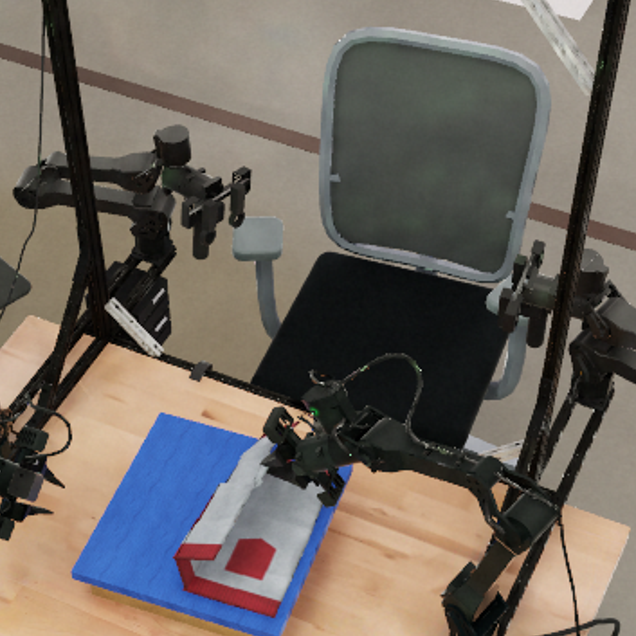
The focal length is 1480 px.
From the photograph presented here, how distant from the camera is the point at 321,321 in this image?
3.378 m

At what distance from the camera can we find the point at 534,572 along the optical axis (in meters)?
2.483

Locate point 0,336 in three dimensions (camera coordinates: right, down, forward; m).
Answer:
(-0.873, 0.048, 4.036)

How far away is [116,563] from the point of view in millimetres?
2381

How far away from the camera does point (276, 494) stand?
8.144 ft

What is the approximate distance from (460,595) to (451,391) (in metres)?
1.024

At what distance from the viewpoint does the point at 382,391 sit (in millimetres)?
3222

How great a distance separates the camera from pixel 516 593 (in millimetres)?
2434

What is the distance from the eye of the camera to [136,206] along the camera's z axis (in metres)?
2.895

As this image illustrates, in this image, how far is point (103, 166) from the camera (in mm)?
2866

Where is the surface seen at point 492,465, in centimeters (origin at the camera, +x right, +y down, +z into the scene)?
(24.2, 20.6, 206.9)
